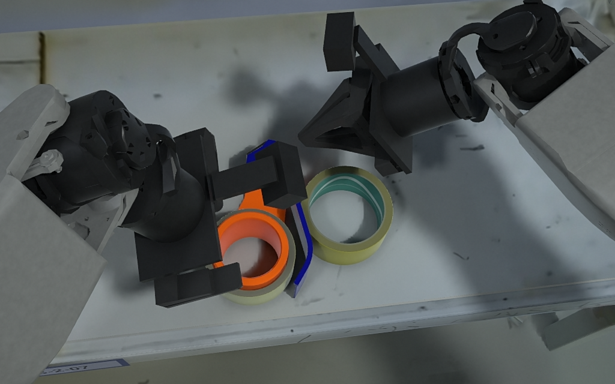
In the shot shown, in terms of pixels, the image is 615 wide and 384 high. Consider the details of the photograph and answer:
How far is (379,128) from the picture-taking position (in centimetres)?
56.1

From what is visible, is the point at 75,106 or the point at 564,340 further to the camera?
the point at 564,340

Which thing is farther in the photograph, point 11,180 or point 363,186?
point 363,186

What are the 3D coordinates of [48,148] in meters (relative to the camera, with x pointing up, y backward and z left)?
(0.024, -0.382, 0.145)

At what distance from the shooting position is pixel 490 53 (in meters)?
0.53

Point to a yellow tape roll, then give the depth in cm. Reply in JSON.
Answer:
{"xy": [369, 247], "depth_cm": 67.4}

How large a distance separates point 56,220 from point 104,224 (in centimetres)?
5.4

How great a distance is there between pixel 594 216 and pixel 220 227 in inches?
13.21

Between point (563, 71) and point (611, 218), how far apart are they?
128 mm

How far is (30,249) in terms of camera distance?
354 mm

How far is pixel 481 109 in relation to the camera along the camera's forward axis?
58.0 centimetres

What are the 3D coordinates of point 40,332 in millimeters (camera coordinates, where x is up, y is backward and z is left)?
(-76, -367, 144)

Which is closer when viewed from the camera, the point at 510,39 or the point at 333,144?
the point at 510,39

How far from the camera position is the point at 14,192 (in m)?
0.34

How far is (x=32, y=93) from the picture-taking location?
1.245ft

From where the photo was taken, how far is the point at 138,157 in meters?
0.40

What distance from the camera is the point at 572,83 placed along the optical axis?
0.49 m

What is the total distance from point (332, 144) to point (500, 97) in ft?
0.57
